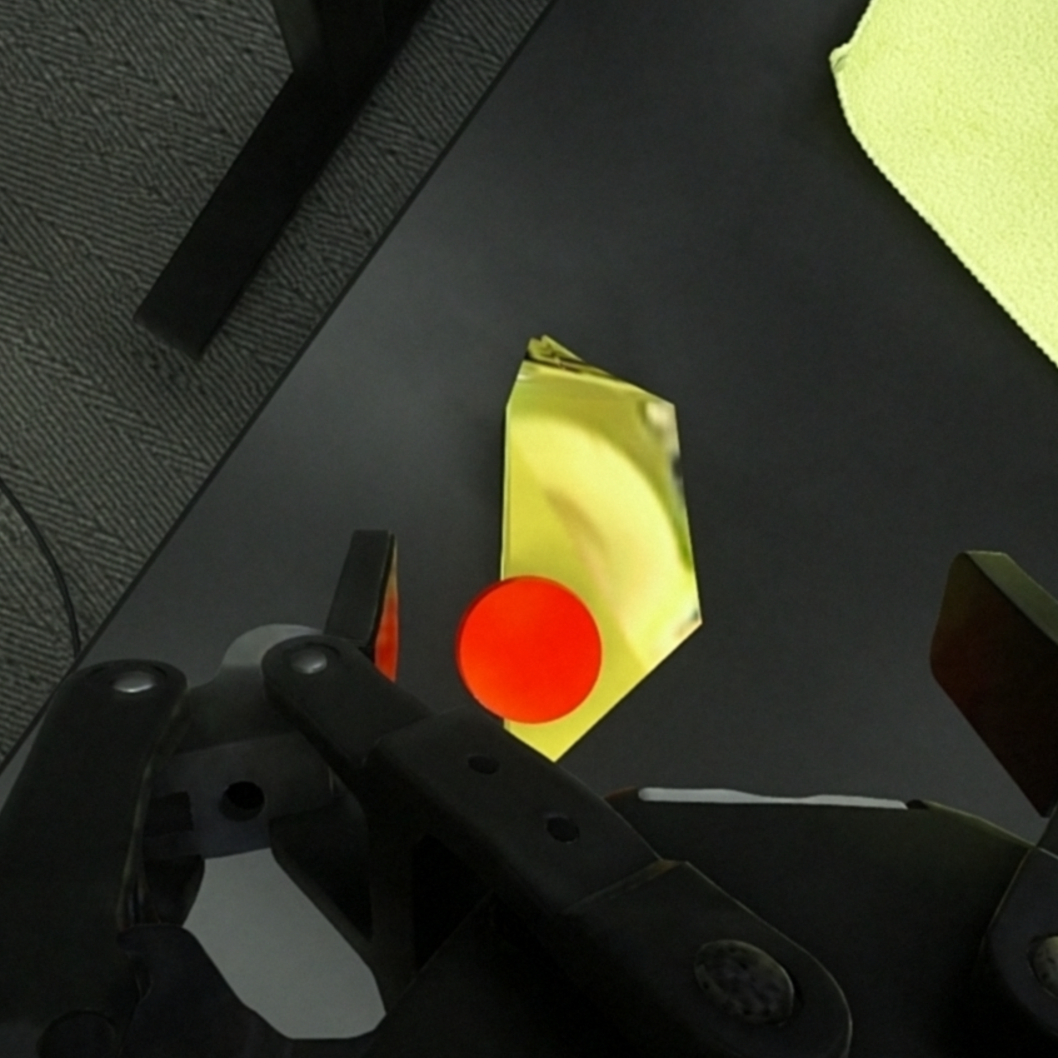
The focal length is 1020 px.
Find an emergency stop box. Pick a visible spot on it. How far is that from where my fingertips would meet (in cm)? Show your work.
Where the fingertips would meet: pixel (654, 553), depth ≈ 17.3 cm
Emergency stop box: pixel (612, 498), depth ≈ 24.3 cm
Forward = object depth − fingertip depth = 24.3 − 17.3 = 7.0 cm
Right of the fingertips ≈ 0.4 cm
Down from the fingertips ≈ -1.0 cm
Distance = √(forward² + right² + down²) = √(7.0² + 0.4² + (-1.0)²) = 7.1 cm
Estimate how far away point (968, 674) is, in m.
0.149
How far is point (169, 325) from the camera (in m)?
0.967
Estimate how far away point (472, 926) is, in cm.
8.4
